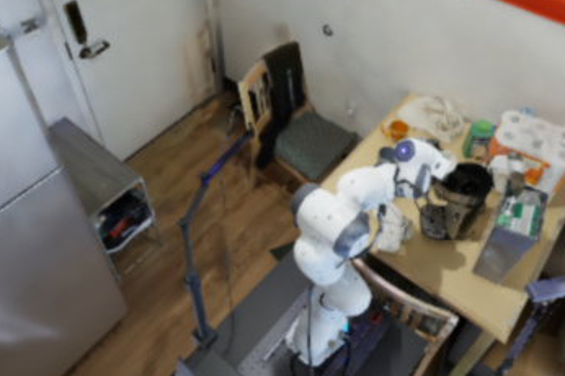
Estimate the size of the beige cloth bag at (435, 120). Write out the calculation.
Real span ≈ 26.2 cm
Edge pixels: (414, 99), (453, 138)
Span in pixels = √((453 − 414)² + (138 − 99)²) = 55 px
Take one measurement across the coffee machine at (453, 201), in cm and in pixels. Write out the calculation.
Real span ≈ 18.3 cm
Edge pixels: (437, 194), (480, 214)
Span in pixels = √((480 − 437)² + (214 − 194)²) = 47 px
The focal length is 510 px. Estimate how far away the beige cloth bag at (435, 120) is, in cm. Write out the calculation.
Distance = focal length × real span / span in pixels = 510 × 26.2 / 55 = 242.9 cm
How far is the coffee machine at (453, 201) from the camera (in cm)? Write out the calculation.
Distance = focal length × real span / span in pixels = 510 × 18.3 / 47 = 198.6 cm
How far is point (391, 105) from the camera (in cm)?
281.7
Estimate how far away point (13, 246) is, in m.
1.66
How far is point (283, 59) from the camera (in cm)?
271.2
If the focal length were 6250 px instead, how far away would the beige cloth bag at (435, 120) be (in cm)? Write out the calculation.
Distance = focal length × real span / span in pixels = 6250 × 26.2 / 55 = 2977.3 cm
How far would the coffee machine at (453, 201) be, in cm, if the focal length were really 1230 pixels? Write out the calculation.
Distance = focal length × real span / span in pixels = 1230 × 18.3 / 47 = 478.9 cm
